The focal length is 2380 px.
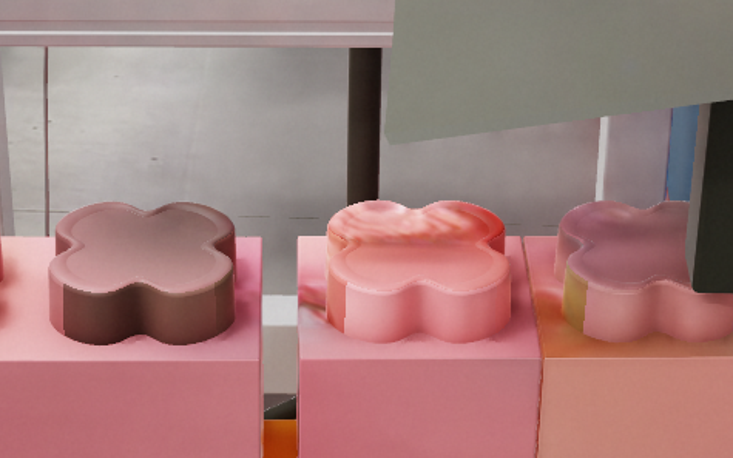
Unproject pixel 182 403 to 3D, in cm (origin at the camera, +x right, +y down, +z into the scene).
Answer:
(-11.4, 10.8, 148.3)

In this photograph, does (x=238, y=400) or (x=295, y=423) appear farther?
(x=295, y=423)

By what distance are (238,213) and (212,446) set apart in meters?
0.737

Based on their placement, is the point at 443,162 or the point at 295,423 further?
the point at 443,162

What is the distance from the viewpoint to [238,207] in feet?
7.319

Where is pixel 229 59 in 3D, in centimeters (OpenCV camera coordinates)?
(-14.3, -17.7, 249.8)

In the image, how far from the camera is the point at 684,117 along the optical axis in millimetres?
1868

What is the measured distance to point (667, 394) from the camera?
149.3 cm

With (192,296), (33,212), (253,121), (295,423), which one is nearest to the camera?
(192,296)

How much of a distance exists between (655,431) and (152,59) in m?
1.110

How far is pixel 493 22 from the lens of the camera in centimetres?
138.6

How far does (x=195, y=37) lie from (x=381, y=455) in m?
0.290

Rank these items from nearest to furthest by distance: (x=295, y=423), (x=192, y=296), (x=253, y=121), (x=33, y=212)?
(x=192, y=296)
(x=295, y=423)
(x=33, y=212)
(x=253, y=121)

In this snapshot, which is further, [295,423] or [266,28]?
[295,423]

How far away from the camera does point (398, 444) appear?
1506 millimetres

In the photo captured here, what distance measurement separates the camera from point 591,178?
2.292 meters

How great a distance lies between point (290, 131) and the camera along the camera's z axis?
2362 mm

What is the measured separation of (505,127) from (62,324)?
13.70 inches

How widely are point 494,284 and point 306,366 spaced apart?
127 mm

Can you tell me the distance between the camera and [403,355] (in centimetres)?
147.5

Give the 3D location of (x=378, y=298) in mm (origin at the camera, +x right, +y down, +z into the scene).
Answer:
(8, 43, 1470)

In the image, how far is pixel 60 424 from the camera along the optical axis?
148.9 centimetres

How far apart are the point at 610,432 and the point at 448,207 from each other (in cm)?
18.3
